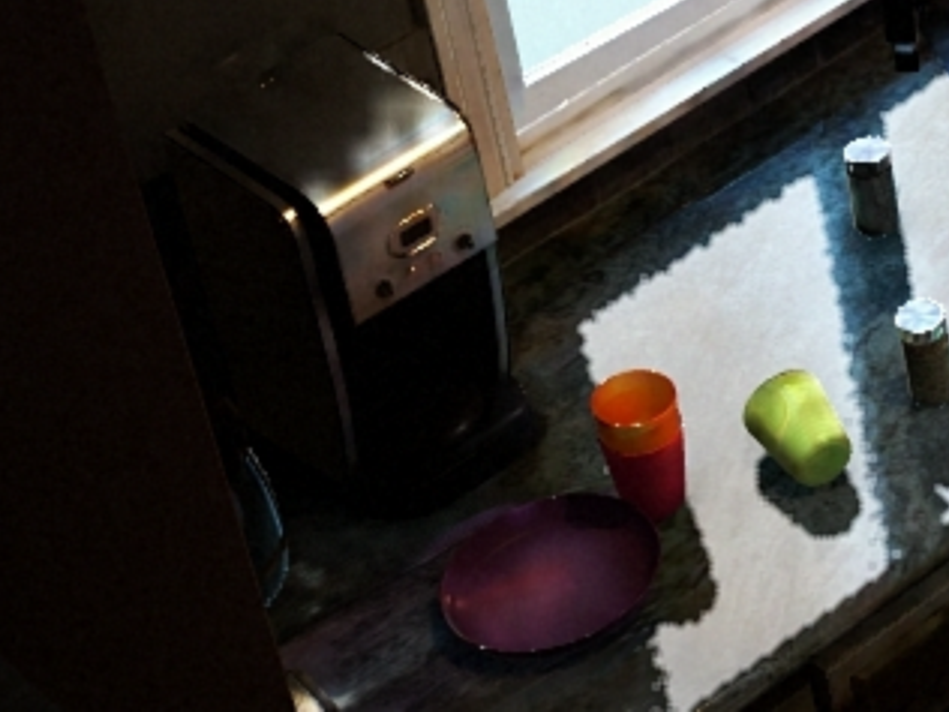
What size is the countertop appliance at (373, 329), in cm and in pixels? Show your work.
True size ≈ 42.5 cm
Opposite edges: (294, 54), (426, 513)
Size in pixels = √((426 − 294)² + (513 − 54)²) = 478 px
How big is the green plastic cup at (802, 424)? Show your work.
True size ≈ 10.5 cm
Opposite edges: (762, 384), (846, 468)
Size in pixels = √((846 − 762)² + (468 − 384)²) = 119 px
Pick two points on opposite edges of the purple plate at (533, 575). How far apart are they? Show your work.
True size ≈ 19.7 cm
Opposite edges: (450, 627), (654, 526)
Size in pixels = √((654 − 450)² + (627 − 526)²) = 228 px
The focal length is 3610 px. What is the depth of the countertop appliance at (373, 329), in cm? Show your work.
Distance = focal length × true size / size in pixels = 3610 × 42.5 / 478 = 321.0 cm
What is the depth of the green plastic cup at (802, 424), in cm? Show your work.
Distance = focal length × true size / size in pixels = 3610 × 10.5 / 119 = 318.5 cm
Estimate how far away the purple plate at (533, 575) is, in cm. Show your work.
Distance = focal length × true size / size in pixels = 3610 × 19.7 / 228 = 311.9 cm
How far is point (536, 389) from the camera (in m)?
3.357
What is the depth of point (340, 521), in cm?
323.8
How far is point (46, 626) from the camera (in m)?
2.085
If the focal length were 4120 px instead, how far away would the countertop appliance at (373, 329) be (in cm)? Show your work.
Distance = focal length × true size / size in pixels = 4120 × 42.5 / 478 = 366.3 cm
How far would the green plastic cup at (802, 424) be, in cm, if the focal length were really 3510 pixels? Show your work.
Distance = focal length × true size / size in pixels = 3510 × 10.5 / 119 = 309.7 cm
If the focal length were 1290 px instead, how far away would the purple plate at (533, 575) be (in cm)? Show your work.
Distance = focal length × true size / size in pixels = 1290 × 19.7 / 228 = 111.5 cm
